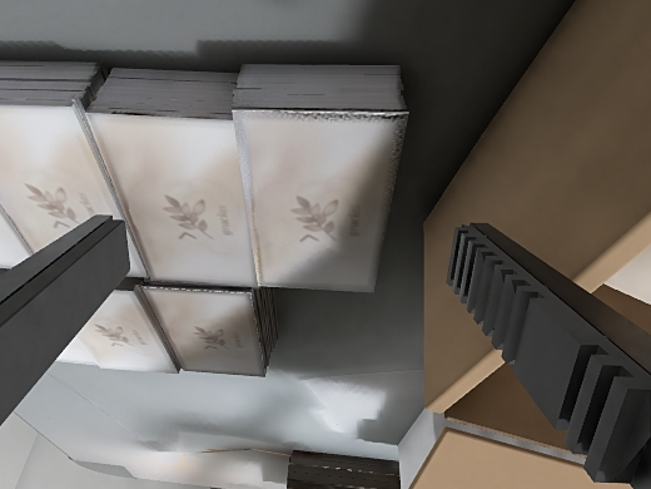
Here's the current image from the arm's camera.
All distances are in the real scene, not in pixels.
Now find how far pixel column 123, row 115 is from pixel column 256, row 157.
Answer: A string stretched from pixel column 256, row 157 to pixel column 123, row 115 would measure 43 millimetres.
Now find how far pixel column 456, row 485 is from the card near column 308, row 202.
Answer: A string stretched from the card near column 308, row 202 to pixel column 456, row 485 would measure 107 millimetres.
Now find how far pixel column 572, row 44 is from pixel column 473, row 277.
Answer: A string stretched from pixel column 473, row 277 to pixel column 572, row 44 would measure 86 millimetres.
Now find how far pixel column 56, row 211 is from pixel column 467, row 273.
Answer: A string stretched from pixel column 467, row 273 to pixel column 56, row 211 would measure 159 millimetres.
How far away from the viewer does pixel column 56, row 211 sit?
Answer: In this image, the depth of pixel column 56, row 211 is roughly 176 millimetres.
